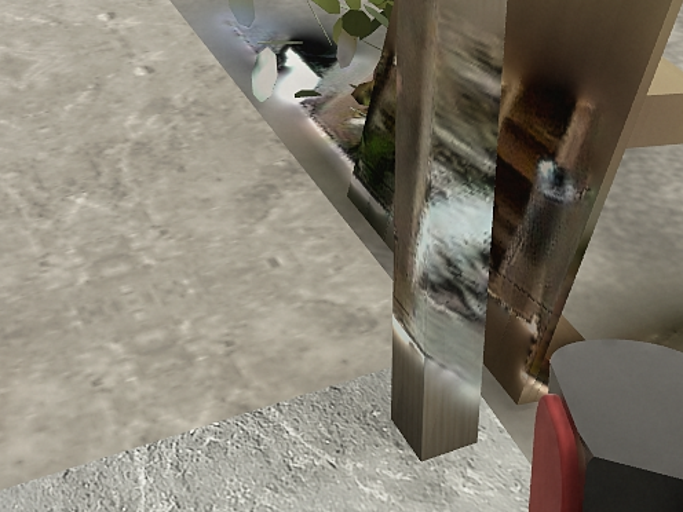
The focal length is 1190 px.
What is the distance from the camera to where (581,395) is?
19.1cm

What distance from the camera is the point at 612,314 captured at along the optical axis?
2080 millimetres

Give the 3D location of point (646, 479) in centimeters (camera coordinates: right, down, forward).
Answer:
(4.2, 3.1, 16.8)

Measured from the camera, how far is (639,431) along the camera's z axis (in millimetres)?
179

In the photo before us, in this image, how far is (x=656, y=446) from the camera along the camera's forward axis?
0.17m

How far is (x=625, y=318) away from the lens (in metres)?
2.07

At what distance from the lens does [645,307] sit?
82.62 inches

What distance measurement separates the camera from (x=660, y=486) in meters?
0.17

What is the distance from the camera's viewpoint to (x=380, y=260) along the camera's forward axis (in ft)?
7.11

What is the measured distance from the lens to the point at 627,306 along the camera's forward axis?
2.10 metres
